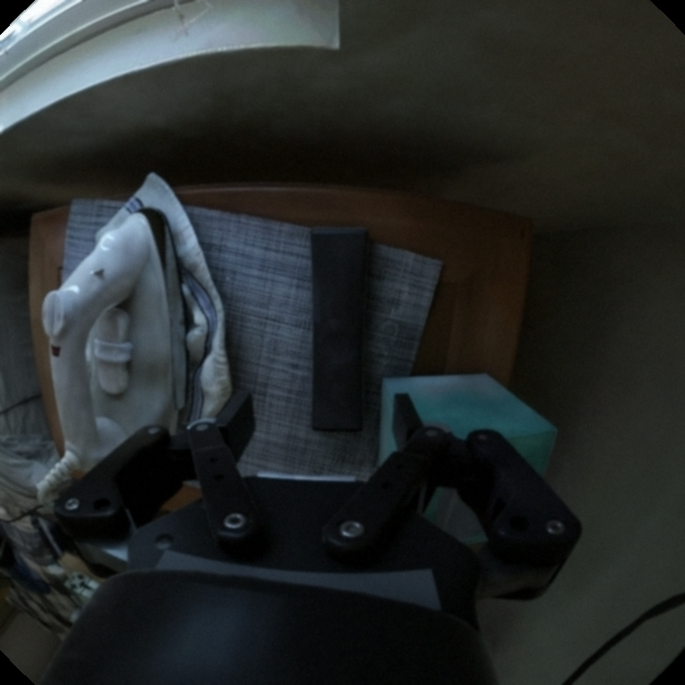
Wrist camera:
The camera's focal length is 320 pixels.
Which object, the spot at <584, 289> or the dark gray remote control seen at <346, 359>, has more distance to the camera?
The spot at <584, 289>
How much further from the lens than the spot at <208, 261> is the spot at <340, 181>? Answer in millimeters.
215 millimetres
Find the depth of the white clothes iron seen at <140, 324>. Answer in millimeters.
244 millimetres
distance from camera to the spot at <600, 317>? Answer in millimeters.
439 millimetres
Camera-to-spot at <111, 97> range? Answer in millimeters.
171 millimetres
